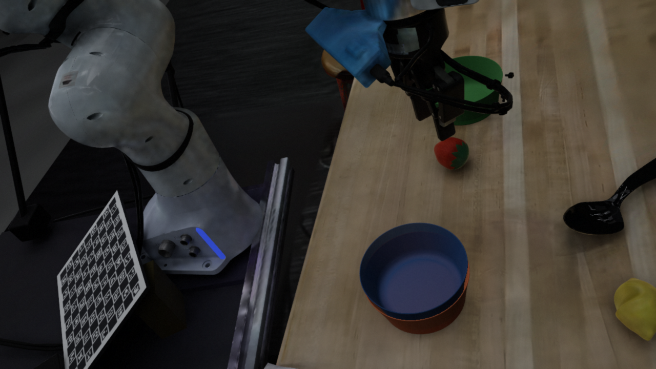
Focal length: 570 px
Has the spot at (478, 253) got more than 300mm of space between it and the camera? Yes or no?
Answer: Yes
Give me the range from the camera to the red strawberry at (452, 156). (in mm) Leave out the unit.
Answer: 758
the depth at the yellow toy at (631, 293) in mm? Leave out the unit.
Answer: 553
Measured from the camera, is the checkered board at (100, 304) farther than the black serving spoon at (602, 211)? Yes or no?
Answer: Yes
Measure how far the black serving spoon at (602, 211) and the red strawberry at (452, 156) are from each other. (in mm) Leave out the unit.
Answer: 195
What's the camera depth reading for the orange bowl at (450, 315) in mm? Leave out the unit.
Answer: 609
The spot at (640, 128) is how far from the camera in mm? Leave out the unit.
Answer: 739
